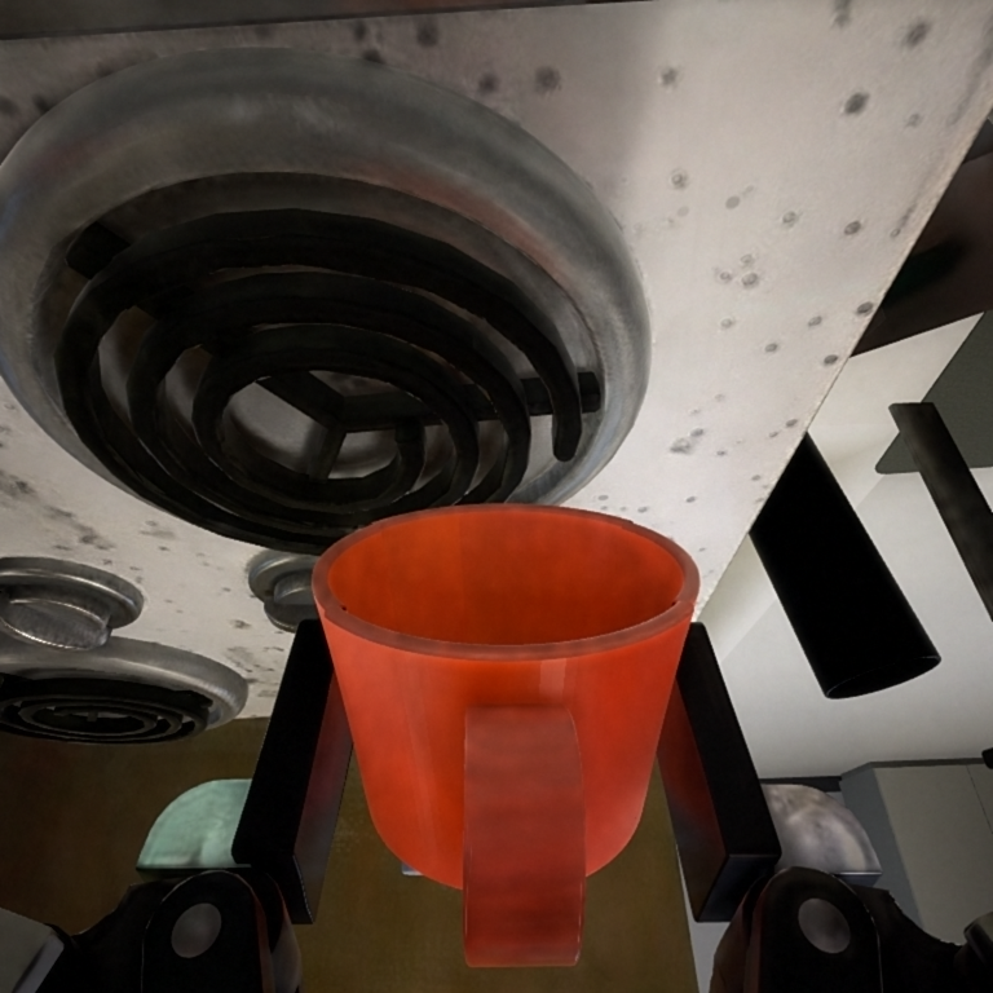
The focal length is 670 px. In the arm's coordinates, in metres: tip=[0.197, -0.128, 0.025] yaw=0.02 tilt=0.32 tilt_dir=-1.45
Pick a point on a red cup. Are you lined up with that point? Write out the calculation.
Red cup: pixel (435, 610)
Spot straight below the gripper: (493, 381)
Offset right in the image ≈ -0.012 m
Offset up in the image ≈ -0.010 m
Image right, in the arm's axes = (cos(yaw), sin(yaw)) = (cos(0.02), sin(0.02)) = (1.000, 0.020)
Image up, in the arm's axes = (-sin(yaw), cos(yaw)) = (-0.020, 1.000)
Move = offset right * image right + offset up * image up = -0.012 * (1.000, 0.020) + (-0.010) * (-0.020, 1.000) = (-0.012, -0.010) m
New position = tip + move = (0.197, -0.128) + (-0.012, -0.010) = (0.185, -0.138) m
Length of the move = sqrt((-0.012)^2 + (-0.010)^2) = 0.016 m
Lined up (within 0.02 m)? 0.016 < 0.02, so yes
